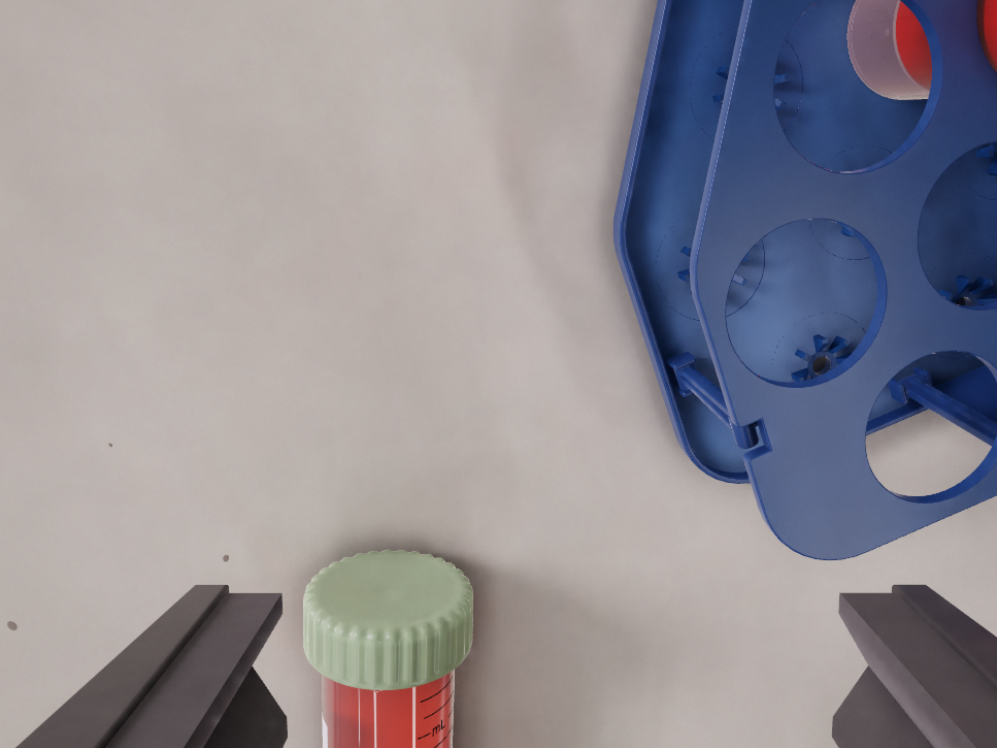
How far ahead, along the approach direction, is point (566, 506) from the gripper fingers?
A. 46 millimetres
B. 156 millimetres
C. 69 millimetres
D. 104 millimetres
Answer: C
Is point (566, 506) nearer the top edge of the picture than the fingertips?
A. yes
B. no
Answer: A
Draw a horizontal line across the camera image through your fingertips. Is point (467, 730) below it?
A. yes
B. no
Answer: A
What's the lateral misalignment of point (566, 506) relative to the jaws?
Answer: right by 5 millimetres
